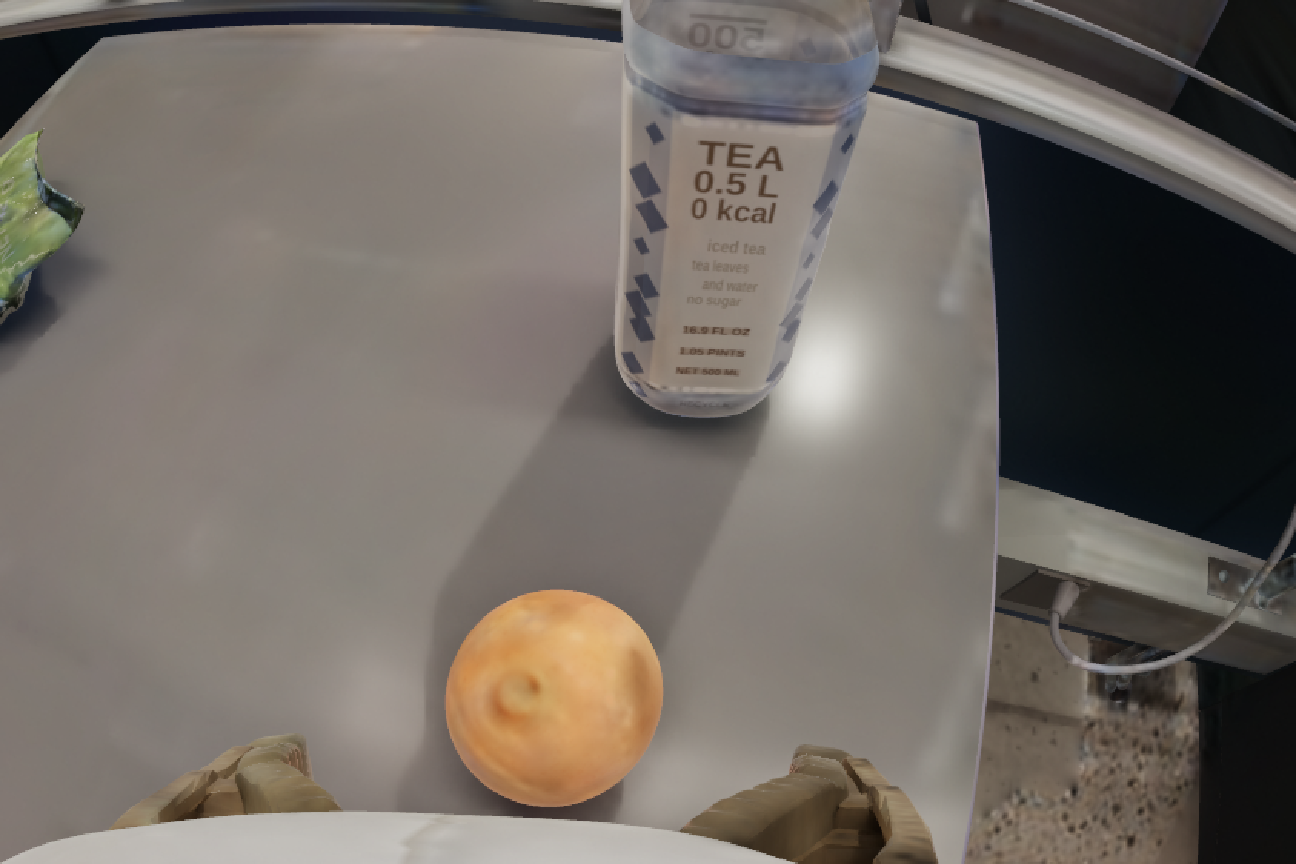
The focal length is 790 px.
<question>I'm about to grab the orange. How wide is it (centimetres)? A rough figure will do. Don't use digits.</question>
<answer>Five centimetres</answer>
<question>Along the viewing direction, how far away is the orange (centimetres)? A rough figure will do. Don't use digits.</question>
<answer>Eighteen centimetres</answer>
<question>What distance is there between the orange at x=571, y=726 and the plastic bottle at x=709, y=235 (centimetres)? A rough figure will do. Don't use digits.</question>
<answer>Thirteen centimetres</answer>
